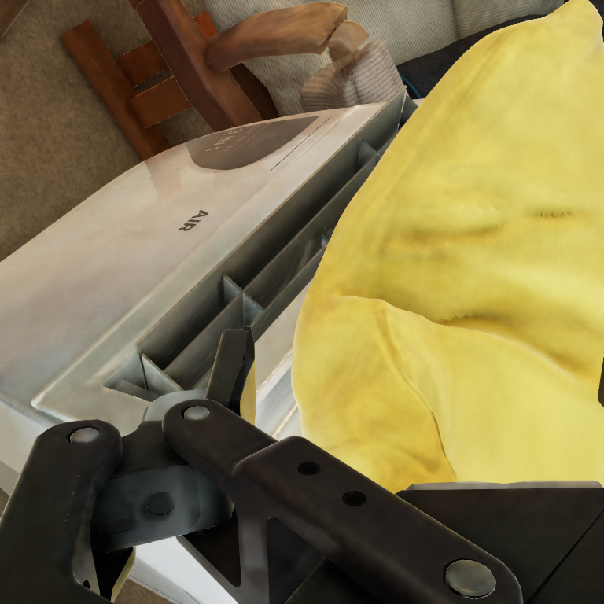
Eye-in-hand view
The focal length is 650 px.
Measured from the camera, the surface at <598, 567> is 3.3 inches away.
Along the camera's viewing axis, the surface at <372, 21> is 39.6 inches out.
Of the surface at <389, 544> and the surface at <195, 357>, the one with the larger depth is the surface at <195, 357>.
